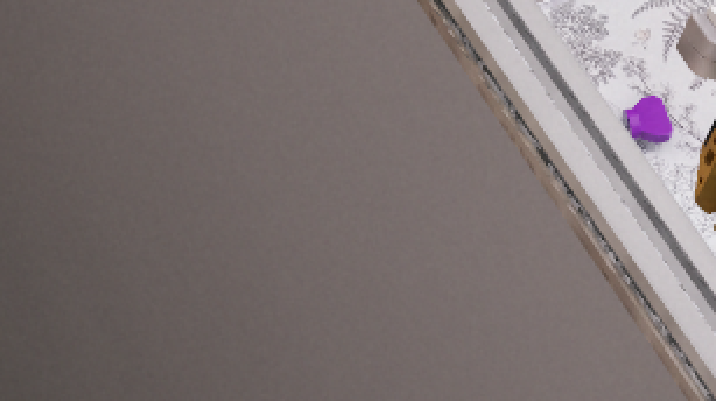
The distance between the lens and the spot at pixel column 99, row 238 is 241 cm.
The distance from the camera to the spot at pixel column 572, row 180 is 175 cm.
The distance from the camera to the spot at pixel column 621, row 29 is 302 cm.
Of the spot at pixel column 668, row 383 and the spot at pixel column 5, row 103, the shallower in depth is the spot at pixel column 668, row 383.
